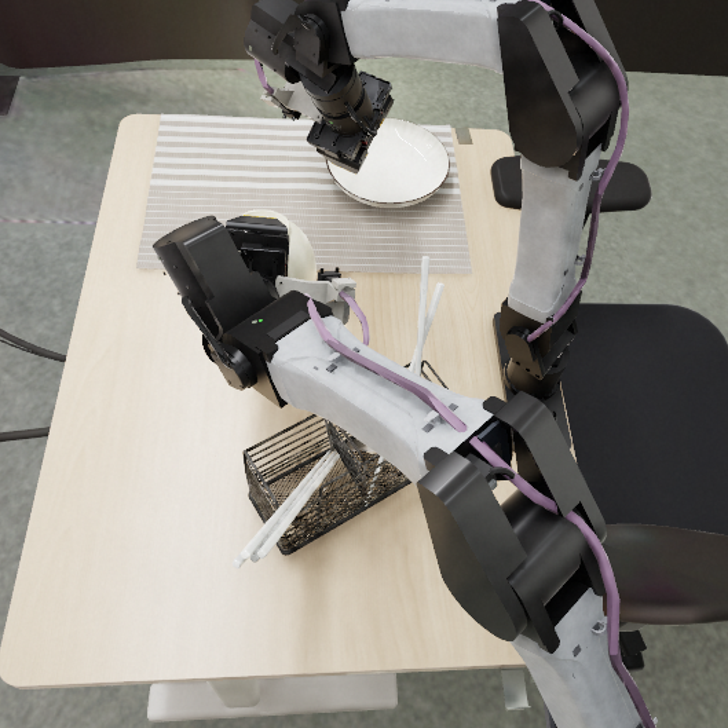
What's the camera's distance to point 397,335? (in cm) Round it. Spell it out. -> ninety-three centimetres
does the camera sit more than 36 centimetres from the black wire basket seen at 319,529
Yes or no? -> yes
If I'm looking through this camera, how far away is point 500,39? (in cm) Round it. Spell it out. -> fifty-five centimetres
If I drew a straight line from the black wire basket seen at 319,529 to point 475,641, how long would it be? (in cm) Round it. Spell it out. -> nineteen centimetres
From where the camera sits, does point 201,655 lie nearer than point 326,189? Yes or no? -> yes
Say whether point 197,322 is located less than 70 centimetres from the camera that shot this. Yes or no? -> yes
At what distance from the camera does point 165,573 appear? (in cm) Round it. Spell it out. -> seventy-five centimetres
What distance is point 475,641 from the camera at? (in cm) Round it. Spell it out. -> seventy-three centimetres
